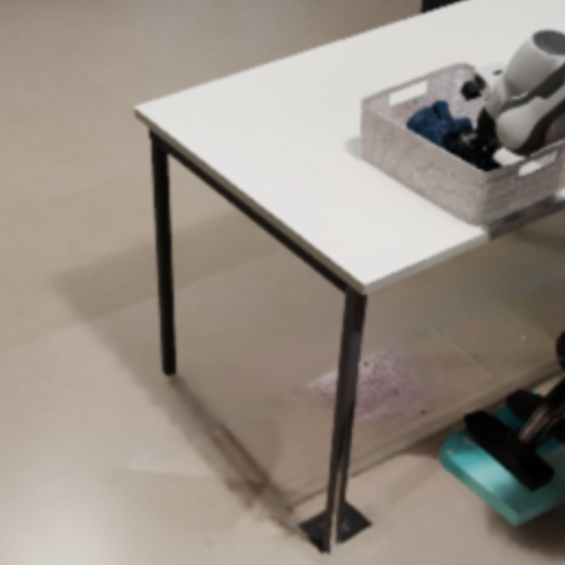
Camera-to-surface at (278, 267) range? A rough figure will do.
The camera is 3.3 metres from the surface at (278, 267).
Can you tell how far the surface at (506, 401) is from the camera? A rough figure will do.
Depth: 2.7 metres.
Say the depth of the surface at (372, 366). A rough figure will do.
The depth is 2.9 metres.
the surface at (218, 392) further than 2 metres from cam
yes
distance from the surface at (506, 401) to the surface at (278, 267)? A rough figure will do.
About 0.8 metres apart.
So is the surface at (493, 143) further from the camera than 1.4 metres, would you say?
yes
